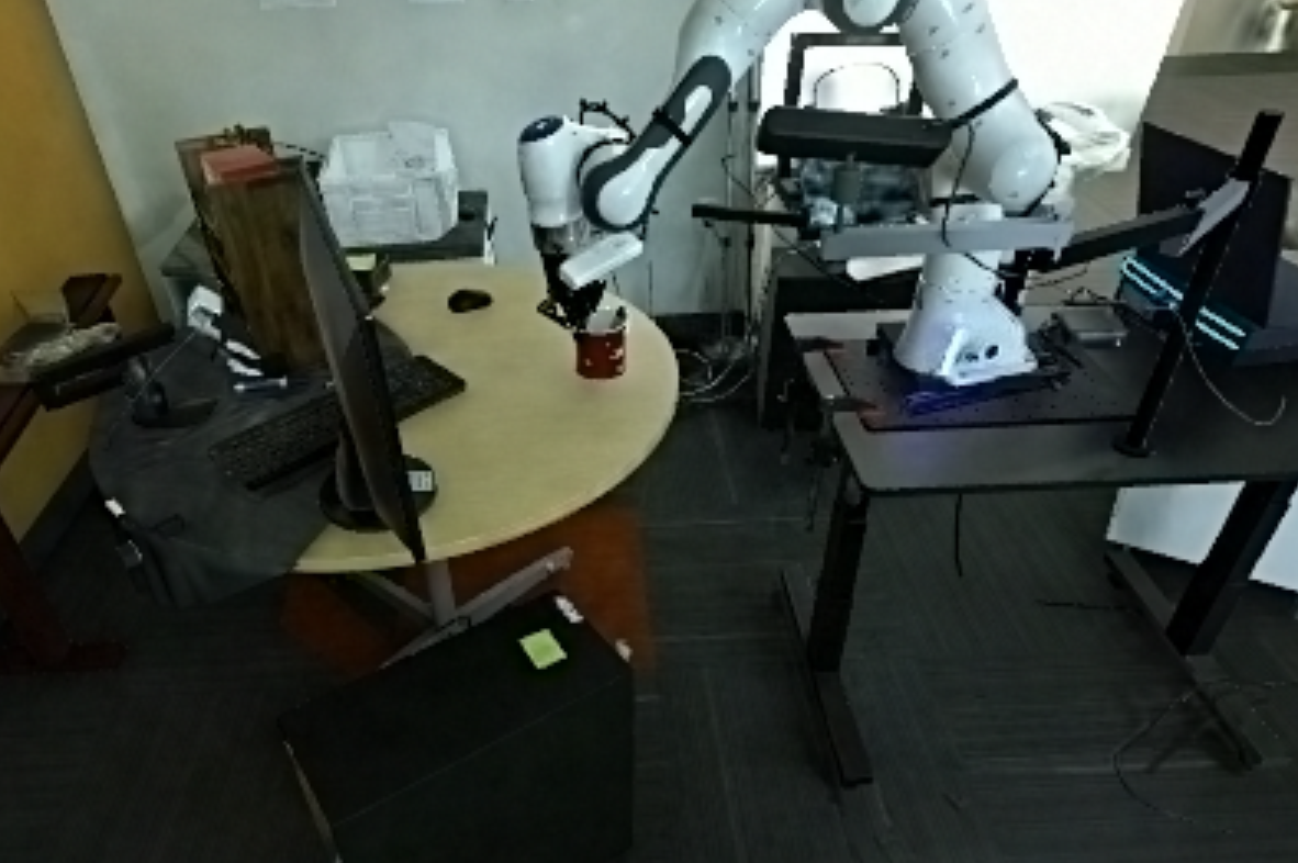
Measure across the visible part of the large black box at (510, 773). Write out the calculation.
Actual size ≈ 50.8 cm
Edges: (329, 856), (635, 717)
Size in pixels = √((635 − 329)² + (856 − 717)²) = 336 px
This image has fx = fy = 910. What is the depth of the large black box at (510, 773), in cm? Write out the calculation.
Depth = focal length × actual size ÷ size in pixels = 910 × 50.8 ÷ 336 = 137.6 cm
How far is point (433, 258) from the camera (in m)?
2.60
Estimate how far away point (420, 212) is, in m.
2.59
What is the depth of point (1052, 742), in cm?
187.4
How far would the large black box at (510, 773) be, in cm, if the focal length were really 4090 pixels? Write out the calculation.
Depth = focal length × actual size ÷ size in pixels = 4090 × 50.8 ÷ 336 = 618.4 cm
